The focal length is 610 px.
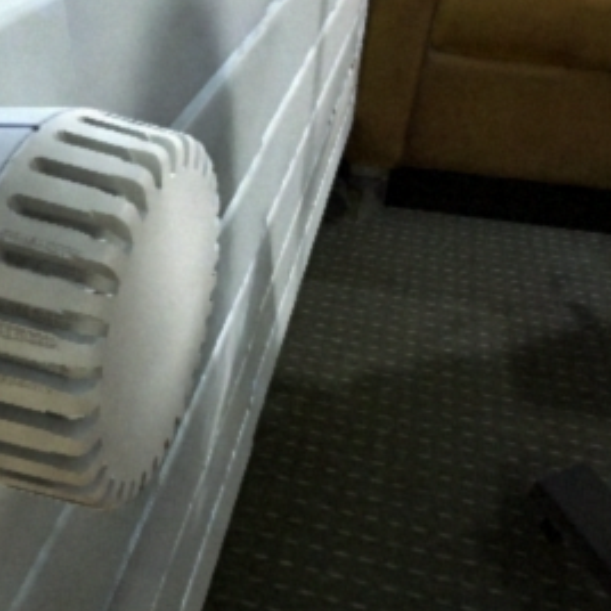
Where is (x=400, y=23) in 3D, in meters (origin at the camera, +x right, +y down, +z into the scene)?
(0.146, -0.443, 0.963)

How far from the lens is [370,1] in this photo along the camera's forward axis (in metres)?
0.950

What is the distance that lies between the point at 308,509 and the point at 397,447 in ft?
0.480

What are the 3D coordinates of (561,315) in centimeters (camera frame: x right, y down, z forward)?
(40.7, 1.6, 100.5)

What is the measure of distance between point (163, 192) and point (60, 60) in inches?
1.80

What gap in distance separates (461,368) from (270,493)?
348 millimetres

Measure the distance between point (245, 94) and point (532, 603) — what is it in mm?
599

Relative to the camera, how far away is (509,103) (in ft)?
3.397

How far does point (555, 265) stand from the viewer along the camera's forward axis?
1110 millimetres

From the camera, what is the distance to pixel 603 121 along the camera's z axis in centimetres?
104.2

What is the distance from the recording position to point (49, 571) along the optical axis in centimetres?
17.4

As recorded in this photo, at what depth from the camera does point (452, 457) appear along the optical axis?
77.4 centimetres

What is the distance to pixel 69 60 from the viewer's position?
0.111 metres

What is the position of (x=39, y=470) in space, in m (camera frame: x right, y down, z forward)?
(-0.035, 0.022, 0.077)

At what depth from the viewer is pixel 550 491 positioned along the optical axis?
25.86 inches

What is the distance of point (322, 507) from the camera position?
2.303 ft
